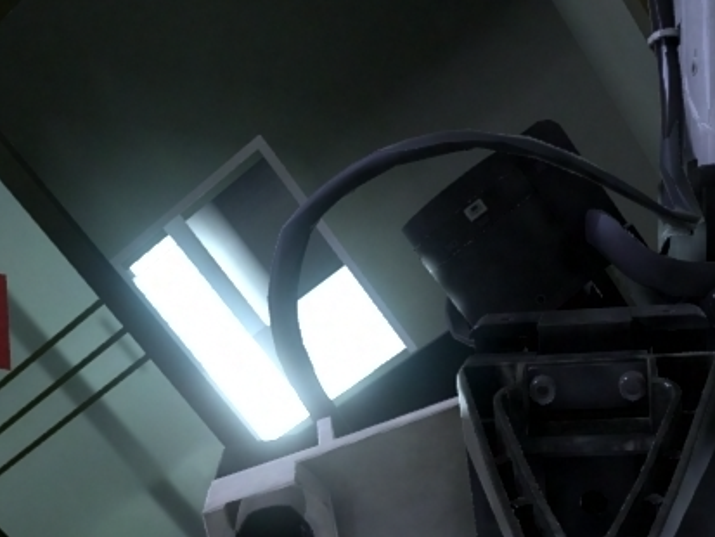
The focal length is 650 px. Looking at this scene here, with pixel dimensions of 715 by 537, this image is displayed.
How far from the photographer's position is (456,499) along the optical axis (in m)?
0.189

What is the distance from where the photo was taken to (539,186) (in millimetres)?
239

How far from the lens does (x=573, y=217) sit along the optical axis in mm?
236

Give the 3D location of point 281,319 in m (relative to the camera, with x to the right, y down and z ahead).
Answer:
(-0.023, 0.020, 0.237)

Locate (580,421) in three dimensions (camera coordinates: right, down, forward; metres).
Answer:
(0.054, 0.037, 0.144)

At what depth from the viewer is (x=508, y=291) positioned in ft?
0.761

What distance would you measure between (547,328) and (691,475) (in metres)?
0.057

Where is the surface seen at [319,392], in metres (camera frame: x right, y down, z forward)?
(-0.011, 0.044, 0.228)

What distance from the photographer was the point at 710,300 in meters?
0.196

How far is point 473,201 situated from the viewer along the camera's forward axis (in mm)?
233

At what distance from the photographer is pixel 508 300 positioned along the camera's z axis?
9.16 inches

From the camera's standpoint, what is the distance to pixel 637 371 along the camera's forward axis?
5.40 inches

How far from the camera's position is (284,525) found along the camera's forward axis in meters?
0.190
